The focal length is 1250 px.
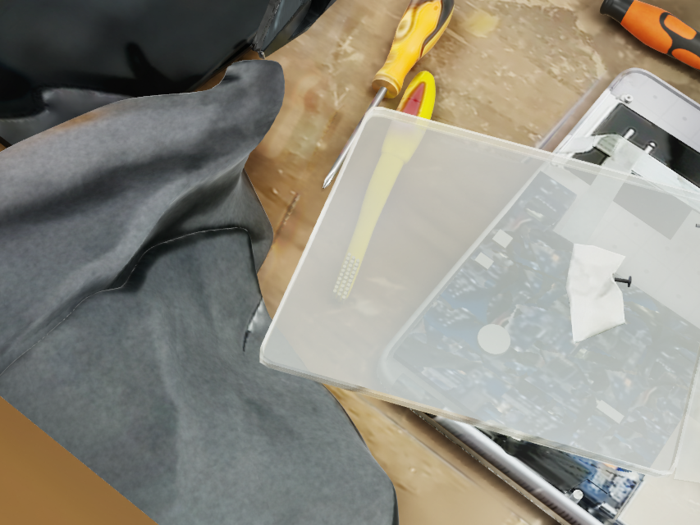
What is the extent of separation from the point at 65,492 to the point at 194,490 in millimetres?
342

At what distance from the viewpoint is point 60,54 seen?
24.36 inches

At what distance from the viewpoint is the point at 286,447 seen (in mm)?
500

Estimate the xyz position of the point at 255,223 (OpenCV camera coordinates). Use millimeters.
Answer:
(-43, -18, 575)

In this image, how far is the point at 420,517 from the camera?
1.736 feet

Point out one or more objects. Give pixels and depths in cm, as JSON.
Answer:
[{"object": "clear organizer box", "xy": [618, 271], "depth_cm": 57.1}]

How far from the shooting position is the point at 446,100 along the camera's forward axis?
641 millimetres

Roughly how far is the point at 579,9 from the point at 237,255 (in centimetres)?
25.6

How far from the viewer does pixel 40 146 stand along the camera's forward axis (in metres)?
0.53

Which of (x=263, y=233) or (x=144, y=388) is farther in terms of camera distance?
(x=263, y=233)

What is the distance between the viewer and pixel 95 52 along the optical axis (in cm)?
62.2

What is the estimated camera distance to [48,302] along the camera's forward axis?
49.2 cm

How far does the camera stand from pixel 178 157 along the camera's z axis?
0.53 m

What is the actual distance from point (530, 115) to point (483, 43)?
0.166 feet

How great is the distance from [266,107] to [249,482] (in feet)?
0.51

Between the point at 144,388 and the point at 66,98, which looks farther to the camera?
the point at 66,98

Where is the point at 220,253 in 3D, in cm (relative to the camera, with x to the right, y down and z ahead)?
(-5.7, -0.4, 54.9)

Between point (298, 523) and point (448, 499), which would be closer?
point (298, 523)
